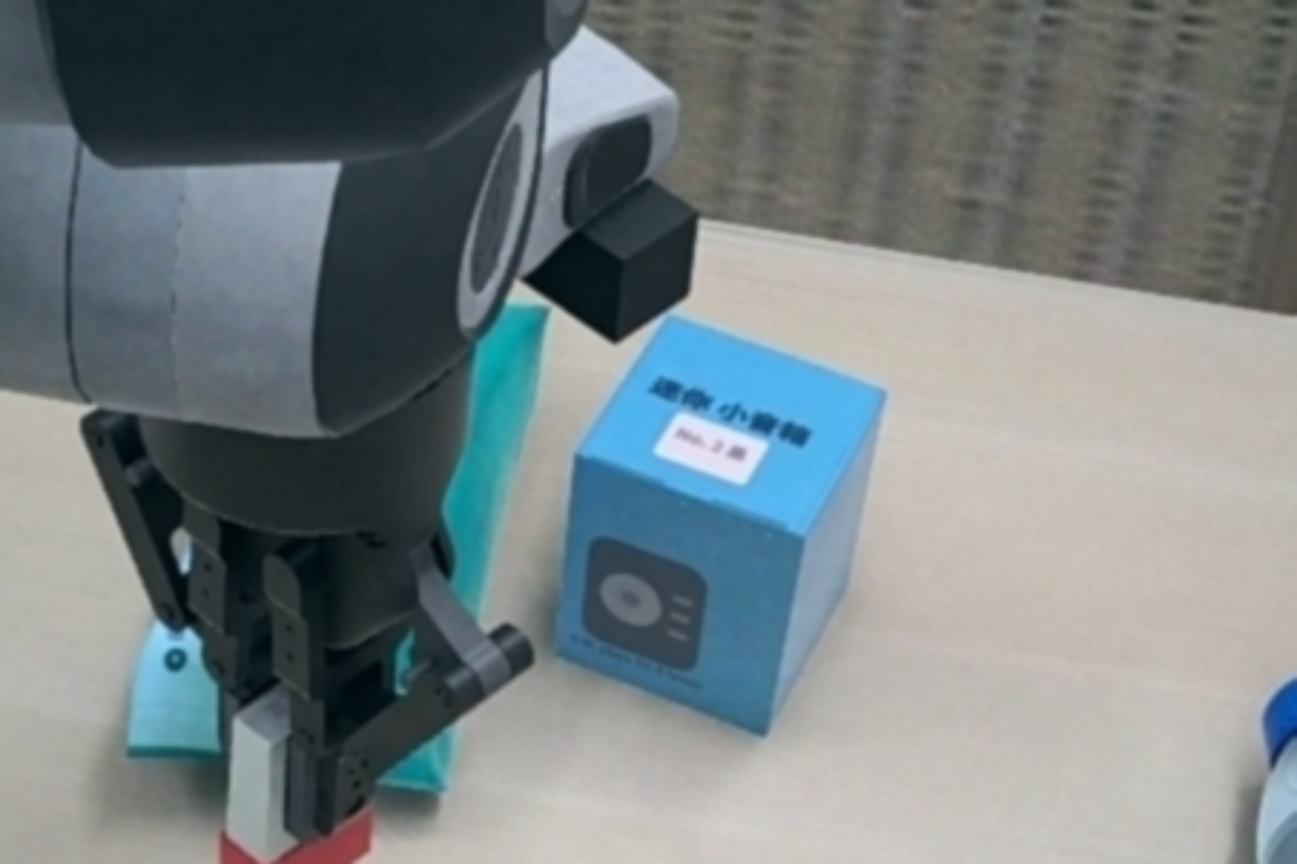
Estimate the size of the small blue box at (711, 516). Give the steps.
Physical size ≈ 10.6 cm
Endpoints: (646, 691), (774, 350)
Size in pixels = √((774 - 646)² + (691 - 350)²) = 364 px
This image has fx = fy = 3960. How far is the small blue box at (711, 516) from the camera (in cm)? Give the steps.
Depth = focal length × physical size / size in pixels = 3960 × 10.6 / 364 = 115.3 cm
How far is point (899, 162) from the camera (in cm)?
200.3
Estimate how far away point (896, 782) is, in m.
1.147
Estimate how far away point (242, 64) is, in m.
0.313
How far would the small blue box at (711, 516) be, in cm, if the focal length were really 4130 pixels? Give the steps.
Depth = focal length × physical size / size in pixels = 4130 × 10.6 / 364 = 120.3 cm
